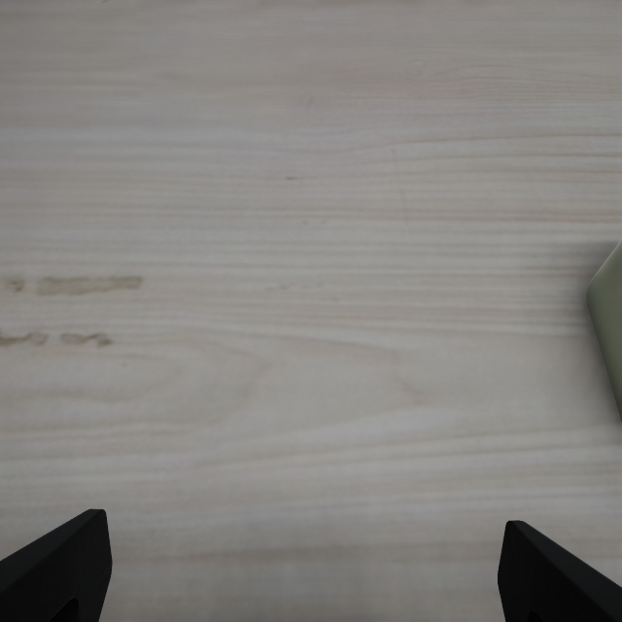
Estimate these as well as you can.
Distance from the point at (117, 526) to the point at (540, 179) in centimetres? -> 21.2
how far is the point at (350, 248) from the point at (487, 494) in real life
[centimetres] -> 10.3
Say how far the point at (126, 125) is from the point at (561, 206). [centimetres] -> 19.6
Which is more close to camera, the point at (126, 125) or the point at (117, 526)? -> point at (117, 526)
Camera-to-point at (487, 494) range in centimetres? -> 17.7
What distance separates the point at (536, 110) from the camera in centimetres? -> 28.1
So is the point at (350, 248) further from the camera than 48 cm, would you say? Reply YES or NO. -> NO
